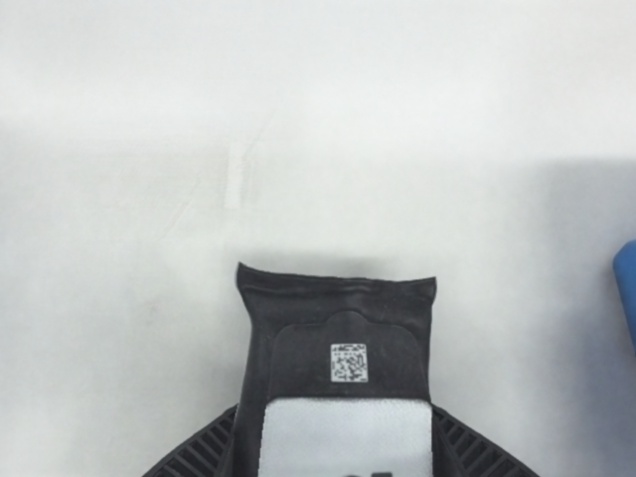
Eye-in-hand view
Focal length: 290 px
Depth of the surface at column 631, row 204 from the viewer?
Approximately 18.1 centimeters.
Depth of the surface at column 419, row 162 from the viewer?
Approximately 18.7 centimeters.
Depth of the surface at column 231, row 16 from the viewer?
Approximately 21.8 centimeters.
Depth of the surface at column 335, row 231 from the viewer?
Approximately 17.4 centimeters.
